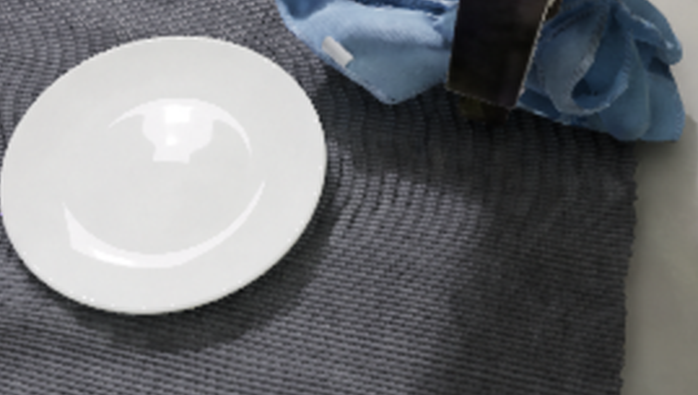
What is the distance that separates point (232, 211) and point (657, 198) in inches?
7.22

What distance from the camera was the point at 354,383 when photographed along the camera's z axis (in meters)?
0.289

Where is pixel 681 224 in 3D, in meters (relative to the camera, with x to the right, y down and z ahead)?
(0.140, 0.012, 0.331)

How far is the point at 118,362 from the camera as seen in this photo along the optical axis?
0.295 metres

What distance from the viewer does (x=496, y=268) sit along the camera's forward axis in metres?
0.316

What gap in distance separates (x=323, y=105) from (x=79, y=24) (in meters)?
0.133

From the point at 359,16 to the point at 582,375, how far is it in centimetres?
16.8

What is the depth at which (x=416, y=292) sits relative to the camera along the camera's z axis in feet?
1.014

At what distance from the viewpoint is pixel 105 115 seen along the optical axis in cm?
34.4

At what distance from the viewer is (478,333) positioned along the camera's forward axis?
0.302 meters

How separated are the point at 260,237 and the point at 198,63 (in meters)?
0.097

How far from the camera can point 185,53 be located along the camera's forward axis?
14.05 inches

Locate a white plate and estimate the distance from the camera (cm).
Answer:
[211, 206], 32.1 cm

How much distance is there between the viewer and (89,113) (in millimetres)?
344

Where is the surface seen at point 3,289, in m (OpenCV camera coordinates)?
(-0.140, 0.037, 0.303)
